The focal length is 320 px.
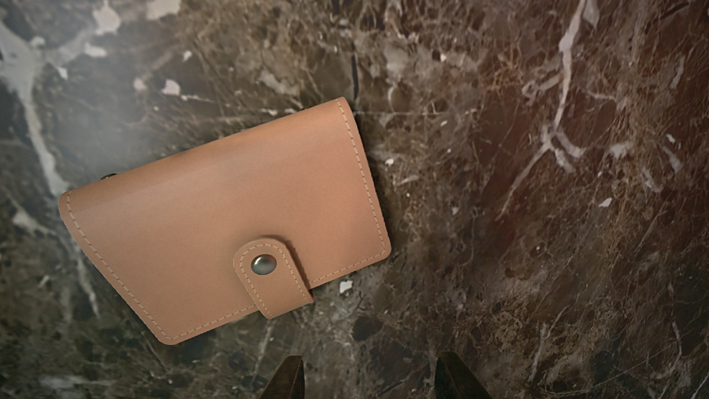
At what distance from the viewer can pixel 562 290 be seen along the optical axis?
7.90 inches

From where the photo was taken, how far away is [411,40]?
0.441 ft

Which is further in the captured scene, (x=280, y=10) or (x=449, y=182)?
(x=449, y=182)

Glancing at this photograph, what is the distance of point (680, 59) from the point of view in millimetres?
167

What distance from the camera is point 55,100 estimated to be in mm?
113

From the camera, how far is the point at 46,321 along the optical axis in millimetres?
136

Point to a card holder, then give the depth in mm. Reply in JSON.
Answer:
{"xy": [264, 230], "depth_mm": 125}

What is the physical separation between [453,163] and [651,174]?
5.08 inches

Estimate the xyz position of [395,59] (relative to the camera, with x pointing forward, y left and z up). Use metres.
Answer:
(0.135, -0.017, 0.059)

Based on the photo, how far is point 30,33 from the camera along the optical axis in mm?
106

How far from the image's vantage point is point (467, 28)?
0.453ft

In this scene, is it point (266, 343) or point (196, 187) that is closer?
point (196, 187)

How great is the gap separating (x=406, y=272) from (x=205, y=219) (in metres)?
0.102

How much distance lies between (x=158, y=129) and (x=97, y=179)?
1.20 inches

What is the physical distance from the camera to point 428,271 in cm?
17.3

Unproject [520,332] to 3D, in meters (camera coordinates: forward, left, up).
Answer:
(0.204, -0.105, -0.084)

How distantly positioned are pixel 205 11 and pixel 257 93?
1.26 inches

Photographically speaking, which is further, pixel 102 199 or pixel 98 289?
pixel 98 289
